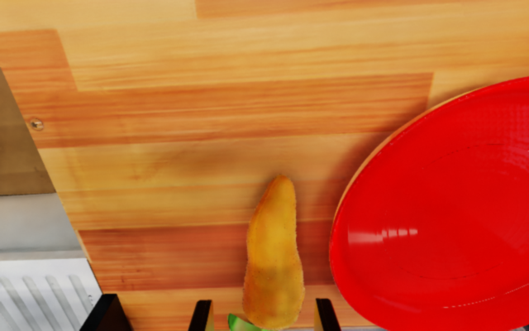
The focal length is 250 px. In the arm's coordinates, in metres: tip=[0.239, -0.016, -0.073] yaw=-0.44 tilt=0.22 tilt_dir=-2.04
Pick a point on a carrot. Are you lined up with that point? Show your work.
Carrot: pixel (267, 256)
Spot straight below the gripper: (264, 273)
Offset right in the image ≈ 0.002 m
Offset up in the image ≈ 0.011 m
Image right, in the arm's axes = (cos(yaw), sin(yaw)) = (cos(-0.44), sin(-0.44)) = (0.905, -0.426)
Image up, in the arm's axes = (-sin(yaw), cos(yaw)) = (0.426, 0.905)
Move = offset right × image right + offset up × image up = 0.002 × (0.905, -0.426) + 0.011 × (0.426, 0.905) = (0.006, 0.009) m
New position = tip + move = (0.239, -0.016) + (0.006, 0.009) = (0.245, -0.007) m
Distance to move = √(0.006² + 0.009²) = 0.011 m
Lined up (within 0.02 m)? 0.011 < 0.02, so yes
